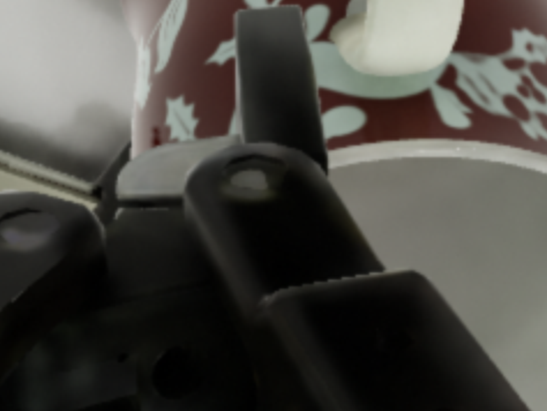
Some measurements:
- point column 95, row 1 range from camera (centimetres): 32
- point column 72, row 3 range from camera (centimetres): 32
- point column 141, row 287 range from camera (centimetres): 12
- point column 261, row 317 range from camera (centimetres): 11
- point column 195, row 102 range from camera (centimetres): 25
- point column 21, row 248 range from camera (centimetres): 12
